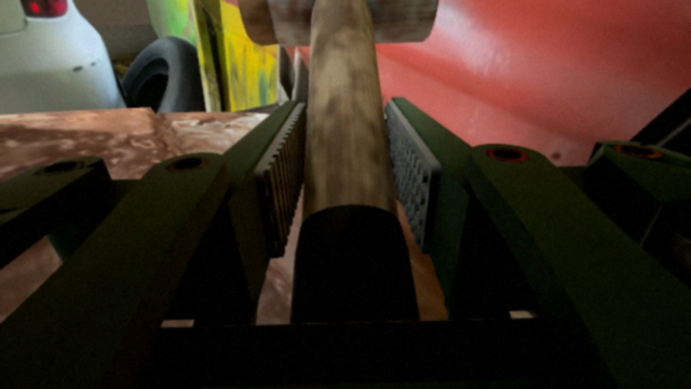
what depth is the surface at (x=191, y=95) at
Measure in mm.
It's about 1121 mm away.
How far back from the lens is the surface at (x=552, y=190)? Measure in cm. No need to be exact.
About 4 cm from the camera.
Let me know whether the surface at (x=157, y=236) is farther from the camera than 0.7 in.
yes
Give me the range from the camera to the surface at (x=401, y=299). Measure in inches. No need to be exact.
Depth: 3 in.
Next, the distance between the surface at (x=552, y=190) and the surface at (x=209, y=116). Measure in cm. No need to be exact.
I get 33 cm.
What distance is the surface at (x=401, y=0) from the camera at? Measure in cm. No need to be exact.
The surface at (x=401, y=0) sits about 16 cm away.
